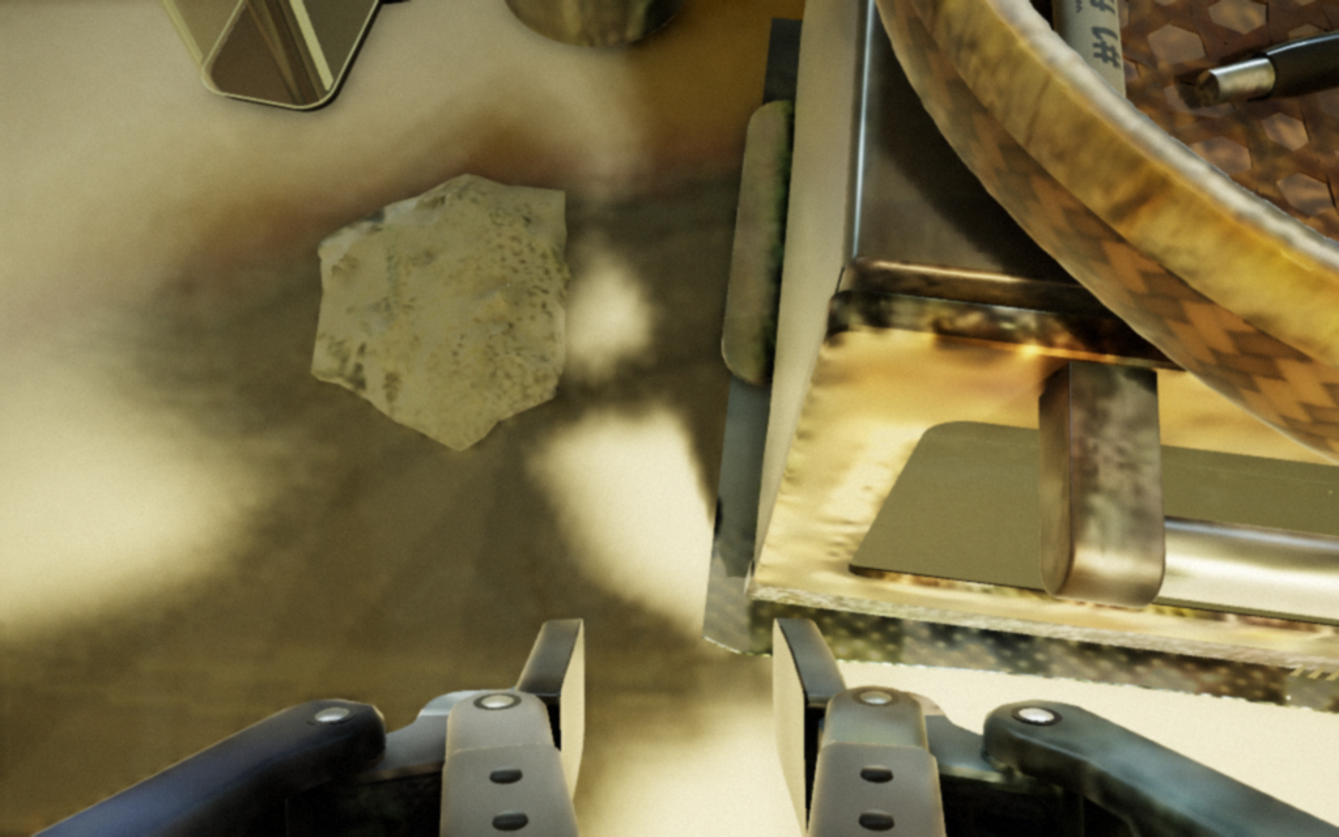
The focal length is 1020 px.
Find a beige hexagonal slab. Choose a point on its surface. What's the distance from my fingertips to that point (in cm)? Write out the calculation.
Where the fingertips would meet: at (682, 676), depth ≈ 17.3 cm
Beige hexagonal slab: at (492, 266), depth ≈ 48.2 cm
Ahead = object depth − fingertip depth = 48.2 − 17.3 = 30.9 cm
Right of the fingertips ≈ -8.6 cm
Down from the fingertips ≈ -11.6 cm
Distance = √(ahead² + right² + down²) = √(30.9² + (-8.6)² + (-11.6)²) = 34.1 cm
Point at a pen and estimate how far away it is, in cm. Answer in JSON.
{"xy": [1246, 80], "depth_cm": 19.0}
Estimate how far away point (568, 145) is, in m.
0.53
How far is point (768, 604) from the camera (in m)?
0.42
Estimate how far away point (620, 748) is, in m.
0.40
